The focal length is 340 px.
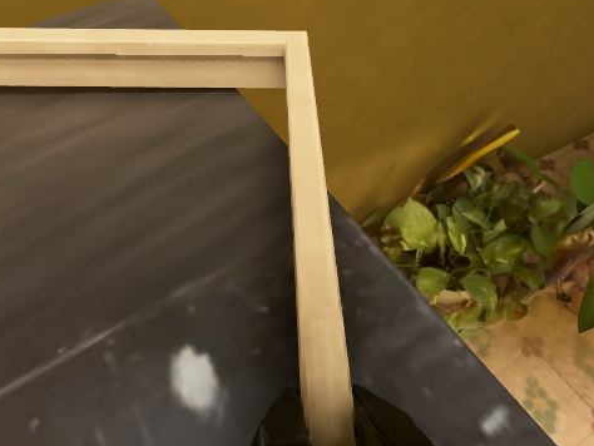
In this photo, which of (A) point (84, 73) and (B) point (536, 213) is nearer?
(A) point (84, 73)

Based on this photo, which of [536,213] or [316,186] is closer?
[316,186]

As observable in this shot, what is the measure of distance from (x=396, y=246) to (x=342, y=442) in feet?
2.446

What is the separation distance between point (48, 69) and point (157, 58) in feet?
0.180

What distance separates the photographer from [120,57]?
0.155m

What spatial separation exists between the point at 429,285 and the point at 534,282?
8.02 inches

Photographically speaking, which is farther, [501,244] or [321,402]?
[501,244]

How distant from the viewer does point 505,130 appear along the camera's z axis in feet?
2.044

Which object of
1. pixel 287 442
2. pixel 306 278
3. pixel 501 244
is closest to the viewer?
pixel 287 442

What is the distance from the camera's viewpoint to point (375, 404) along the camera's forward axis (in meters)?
0.072

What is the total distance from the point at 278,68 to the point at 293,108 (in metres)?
0.052

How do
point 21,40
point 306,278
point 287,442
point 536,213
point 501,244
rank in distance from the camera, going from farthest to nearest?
1. point 501,244
2. point 536,213
3. point 21,40
4. point 306,278
5. point 287,442

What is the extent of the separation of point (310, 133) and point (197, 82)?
84 millimetres

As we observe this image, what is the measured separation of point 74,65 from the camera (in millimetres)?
156

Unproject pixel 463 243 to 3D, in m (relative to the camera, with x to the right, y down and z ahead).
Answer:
(0.332, 0.042, 0.736)

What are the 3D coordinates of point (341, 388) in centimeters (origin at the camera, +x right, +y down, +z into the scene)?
(0.9, 3.6, 7.5)

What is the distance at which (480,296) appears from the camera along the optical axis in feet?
2.615

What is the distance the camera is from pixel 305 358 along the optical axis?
7.8cm

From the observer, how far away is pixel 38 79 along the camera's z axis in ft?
0.526

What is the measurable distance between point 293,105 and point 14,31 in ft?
0.434

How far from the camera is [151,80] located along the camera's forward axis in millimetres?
166

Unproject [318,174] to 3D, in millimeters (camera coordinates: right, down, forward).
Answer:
(6, -15, 110)

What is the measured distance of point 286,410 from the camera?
0.069 meters
